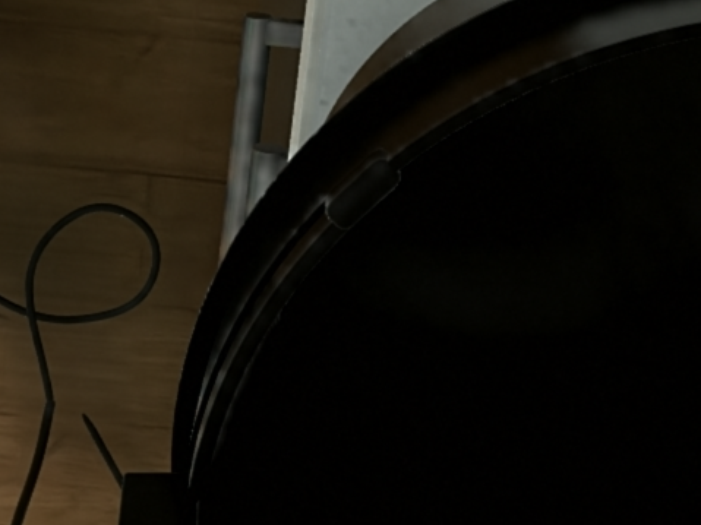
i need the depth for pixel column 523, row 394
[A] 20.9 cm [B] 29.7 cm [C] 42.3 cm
B
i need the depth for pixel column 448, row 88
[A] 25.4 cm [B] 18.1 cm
B
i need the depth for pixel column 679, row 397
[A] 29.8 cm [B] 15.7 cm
A
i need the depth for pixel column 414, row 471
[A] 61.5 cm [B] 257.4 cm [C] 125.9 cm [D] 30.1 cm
D
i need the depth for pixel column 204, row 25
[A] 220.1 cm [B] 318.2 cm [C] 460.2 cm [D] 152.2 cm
D
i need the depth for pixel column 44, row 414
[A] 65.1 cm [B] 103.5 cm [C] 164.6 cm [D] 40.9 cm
C
